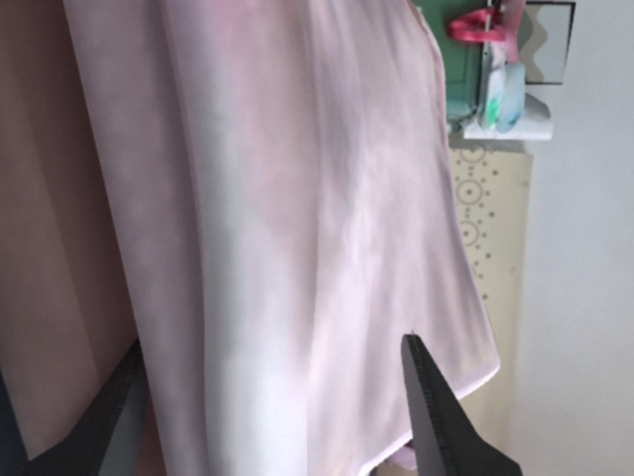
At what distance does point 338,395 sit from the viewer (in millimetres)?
132

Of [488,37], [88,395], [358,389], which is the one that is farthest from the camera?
[488,37]

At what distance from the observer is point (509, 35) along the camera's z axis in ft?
5.344

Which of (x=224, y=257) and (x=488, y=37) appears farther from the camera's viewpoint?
(x=488, y=37)

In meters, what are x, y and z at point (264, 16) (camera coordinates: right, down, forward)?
(-0.008, -0.032, 0.070)

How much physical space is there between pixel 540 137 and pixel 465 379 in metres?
1.826

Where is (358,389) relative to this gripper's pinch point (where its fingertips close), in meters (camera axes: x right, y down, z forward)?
(0.023, 0.028, 0.045)

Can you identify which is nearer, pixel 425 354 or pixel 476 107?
pixel 425 354

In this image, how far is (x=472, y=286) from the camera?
1.037ft

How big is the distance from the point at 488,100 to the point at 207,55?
169.6 centimetres

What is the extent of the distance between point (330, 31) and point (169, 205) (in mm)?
58

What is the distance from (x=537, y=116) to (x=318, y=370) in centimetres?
194.2

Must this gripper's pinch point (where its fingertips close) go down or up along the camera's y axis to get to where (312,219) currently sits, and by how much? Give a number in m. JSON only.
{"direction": "up", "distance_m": 0.026}

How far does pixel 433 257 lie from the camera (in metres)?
0.264

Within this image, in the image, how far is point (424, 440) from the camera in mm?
97

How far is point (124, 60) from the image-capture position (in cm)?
8.2

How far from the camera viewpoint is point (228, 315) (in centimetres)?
8.1

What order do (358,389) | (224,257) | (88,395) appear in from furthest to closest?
1. (358,389)
2. (88,395)
3. (224,257)

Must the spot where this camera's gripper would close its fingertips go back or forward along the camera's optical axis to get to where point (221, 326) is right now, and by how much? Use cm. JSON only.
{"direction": "back", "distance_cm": 3.5}

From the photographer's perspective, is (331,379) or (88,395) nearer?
(88,395)

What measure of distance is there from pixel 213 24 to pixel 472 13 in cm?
175.4

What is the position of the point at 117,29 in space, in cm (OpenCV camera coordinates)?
(-3.4, -3.6, 8.1)

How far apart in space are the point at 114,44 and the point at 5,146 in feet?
0.091

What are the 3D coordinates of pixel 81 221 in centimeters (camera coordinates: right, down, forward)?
(-4.9, -0.3, 9.9)

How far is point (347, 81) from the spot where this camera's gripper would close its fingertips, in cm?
7.4

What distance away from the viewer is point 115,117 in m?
0.084

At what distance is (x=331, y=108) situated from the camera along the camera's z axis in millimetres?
105
